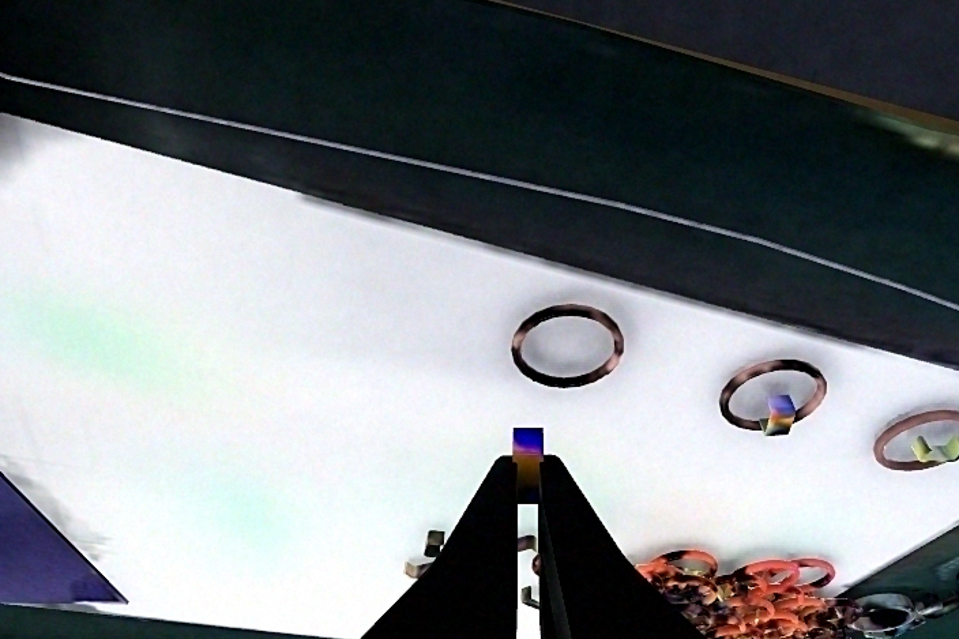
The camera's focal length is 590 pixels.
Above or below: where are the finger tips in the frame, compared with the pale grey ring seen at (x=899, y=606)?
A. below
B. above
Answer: B.
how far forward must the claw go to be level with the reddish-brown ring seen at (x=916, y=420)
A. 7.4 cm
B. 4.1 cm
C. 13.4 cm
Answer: B.
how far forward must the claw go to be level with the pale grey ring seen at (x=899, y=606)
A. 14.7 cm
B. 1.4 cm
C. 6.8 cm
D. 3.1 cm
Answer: C.
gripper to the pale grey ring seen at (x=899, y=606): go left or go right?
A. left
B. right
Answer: B.
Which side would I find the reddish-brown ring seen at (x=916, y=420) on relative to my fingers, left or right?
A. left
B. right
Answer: B.
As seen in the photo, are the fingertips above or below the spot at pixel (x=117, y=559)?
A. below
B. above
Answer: B.
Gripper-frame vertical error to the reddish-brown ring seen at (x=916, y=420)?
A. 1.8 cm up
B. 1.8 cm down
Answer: B.
